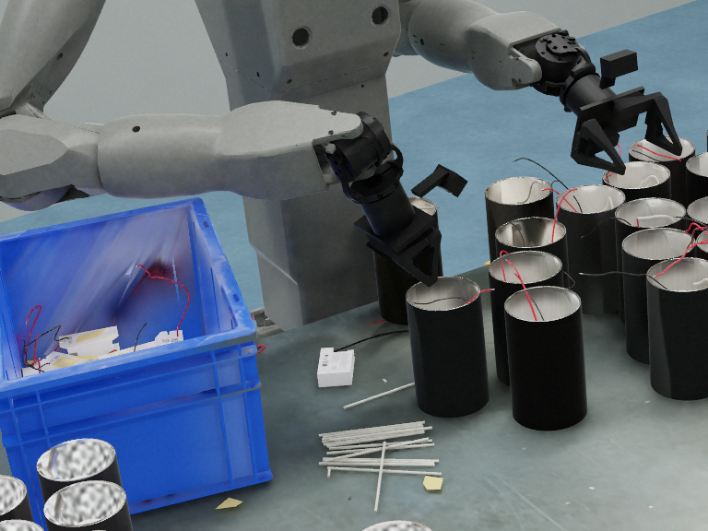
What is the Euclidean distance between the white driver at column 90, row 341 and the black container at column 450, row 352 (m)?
0.51 m
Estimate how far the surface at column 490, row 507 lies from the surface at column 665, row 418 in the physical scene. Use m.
0.28 m
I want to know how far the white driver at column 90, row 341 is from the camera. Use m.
2.52 m
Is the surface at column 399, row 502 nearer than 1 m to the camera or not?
no
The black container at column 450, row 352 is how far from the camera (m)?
2.34 m
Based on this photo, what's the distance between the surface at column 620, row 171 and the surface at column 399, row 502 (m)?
0.52 m
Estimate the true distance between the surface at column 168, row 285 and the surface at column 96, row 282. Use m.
0.10 m
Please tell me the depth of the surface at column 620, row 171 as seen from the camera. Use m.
2.37 m
